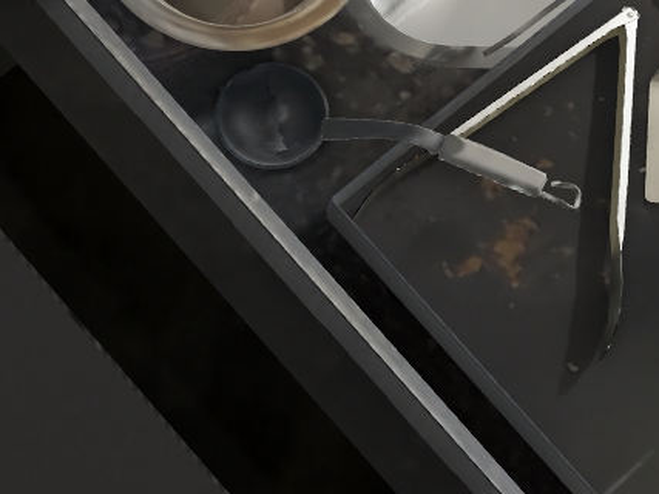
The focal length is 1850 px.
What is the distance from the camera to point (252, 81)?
1494mm

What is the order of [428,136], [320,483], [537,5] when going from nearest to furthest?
[428,136] → [537,5] → [320,483]

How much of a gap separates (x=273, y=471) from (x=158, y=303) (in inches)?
10.33

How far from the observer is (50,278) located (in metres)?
2.367

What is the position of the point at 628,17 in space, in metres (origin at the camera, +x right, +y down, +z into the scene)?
(0.243, -0.186, 1.499)

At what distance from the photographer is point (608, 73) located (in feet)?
4.961

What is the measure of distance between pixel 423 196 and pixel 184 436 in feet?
3.077

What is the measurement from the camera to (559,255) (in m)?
1.472

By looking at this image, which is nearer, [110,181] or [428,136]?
[428,136]

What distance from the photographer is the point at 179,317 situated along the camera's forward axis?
7.774 feet

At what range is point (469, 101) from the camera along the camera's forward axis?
1.497 metres

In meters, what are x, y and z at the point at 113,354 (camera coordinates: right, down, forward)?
(-0.275, 0.137, 2.350)

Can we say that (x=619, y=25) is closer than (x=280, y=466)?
Yes

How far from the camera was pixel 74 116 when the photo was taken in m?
1.490

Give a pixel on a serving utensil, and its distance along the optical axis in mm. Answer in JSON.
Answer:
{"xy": [267, 116], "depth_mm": 1500}

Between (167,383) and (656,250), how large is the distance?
39.36 inches

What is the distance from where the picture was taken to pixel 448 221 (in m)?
1.471

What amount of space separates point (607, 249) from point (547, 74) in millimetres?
148
